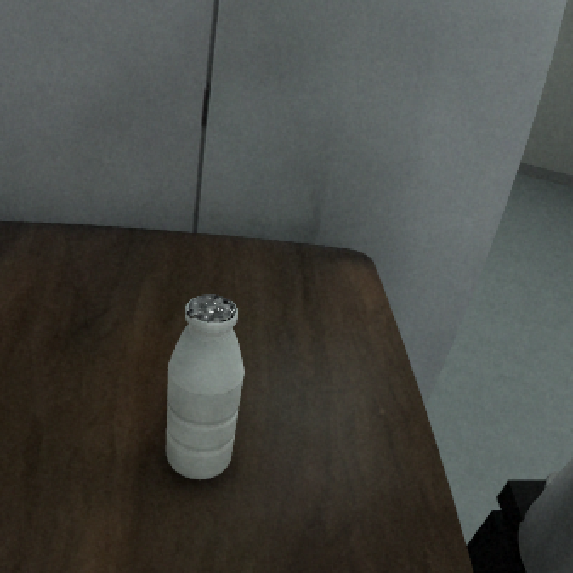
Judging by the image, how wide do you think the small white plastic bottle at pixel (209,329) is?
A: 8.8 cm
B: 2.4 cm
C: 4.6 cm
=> C: 4.6 cm
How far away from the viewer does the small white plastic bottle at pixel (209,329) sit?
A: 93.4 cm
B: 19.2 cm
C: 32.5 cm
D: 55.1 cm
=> C: 32.5 cm
